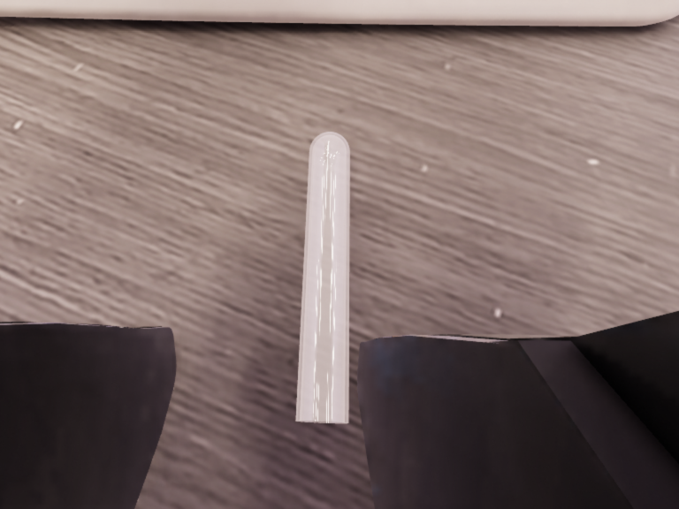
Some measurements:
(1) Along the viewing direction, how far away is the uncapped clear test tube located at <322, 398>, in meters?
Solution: 0.10 meters from the camera.
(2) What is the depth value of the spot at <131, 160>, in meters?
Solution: Looks like 0.13 meters.
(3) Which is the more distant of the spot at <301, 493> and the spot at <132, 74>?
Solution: That's the spot at <132, 74>.
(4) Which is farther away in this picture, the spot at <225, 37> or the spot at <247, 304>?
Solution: The spot at <225, 37> is further away.
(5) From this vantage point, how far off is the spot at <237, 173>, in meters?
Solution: About 0.13 meters from the camera.
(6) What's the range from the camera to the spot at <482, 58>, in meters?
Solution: The camera is 0.16 meters from the spot at <482, 58>.
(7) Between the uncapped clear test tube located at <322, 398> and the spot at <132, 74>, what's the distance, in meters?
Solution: Somewhere around 0.12 meters.
